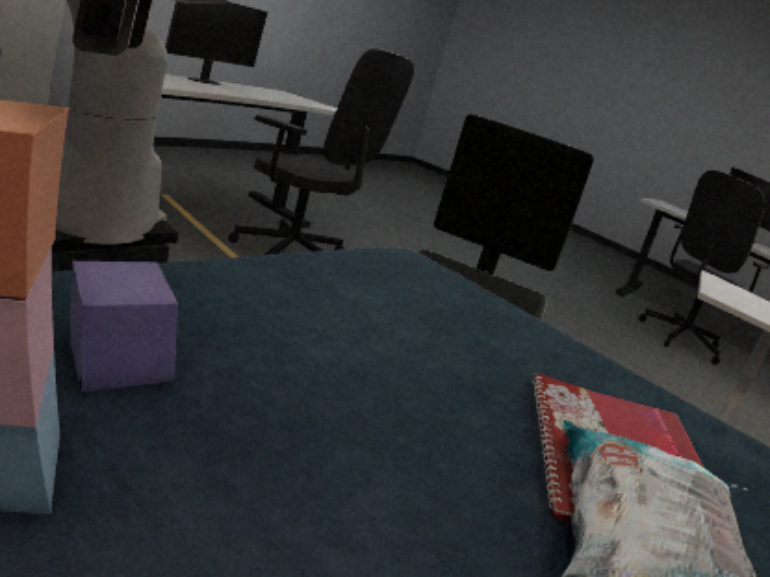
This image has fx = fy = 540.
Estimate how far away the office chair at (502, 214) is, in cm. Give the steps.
Real span ≈ 42.5 cm
Edge pixels: (443, 193), (567, 237)
Span in pixels = √((567 − 443)² + (237 − 193)²) = 132 px
Depth = focal length × real span ÷ span in pixels = 540 × 42.5 ÷ 132 = 173.9 cm
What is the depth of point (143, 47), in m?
0.498
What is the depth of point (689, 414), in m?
0.560
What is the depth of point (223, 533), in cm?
26.8
